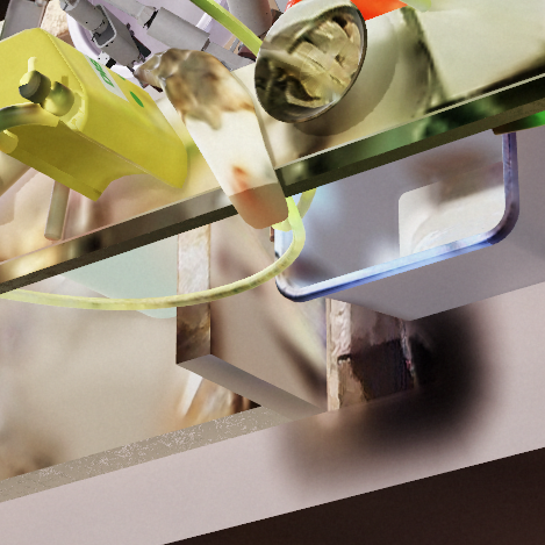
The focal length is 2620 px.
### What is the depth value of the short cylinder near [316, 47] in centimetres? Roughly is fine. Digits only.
362

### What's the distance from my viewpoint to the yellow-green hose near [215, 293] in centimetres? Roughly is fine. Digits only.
440

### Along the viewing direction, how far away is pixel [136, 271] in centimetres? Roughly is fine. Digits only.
479

